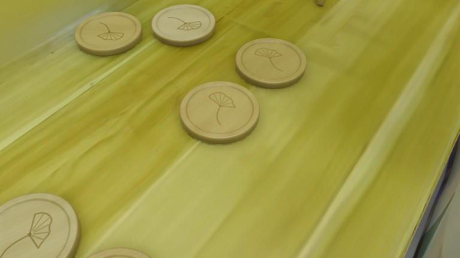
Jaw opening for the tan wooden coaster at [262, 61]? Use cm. 7.6
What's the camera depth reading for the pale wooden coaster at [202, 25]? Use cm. 46.3
